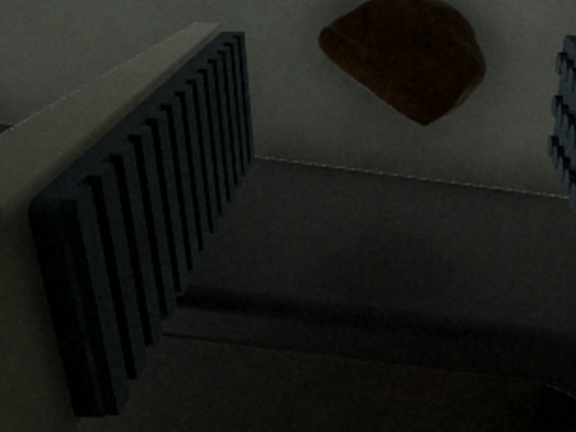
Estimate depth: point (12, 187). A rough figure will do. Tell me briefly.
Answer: It's about 2 inches away.
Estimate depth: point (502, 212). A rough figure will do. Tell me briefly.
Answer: It's about 5 inches away.
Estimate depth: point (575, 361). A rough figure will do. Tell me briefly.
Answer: It's about 4 inches away.
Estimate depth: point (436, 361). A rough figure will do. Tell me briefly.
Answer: It's about 4 inches away.
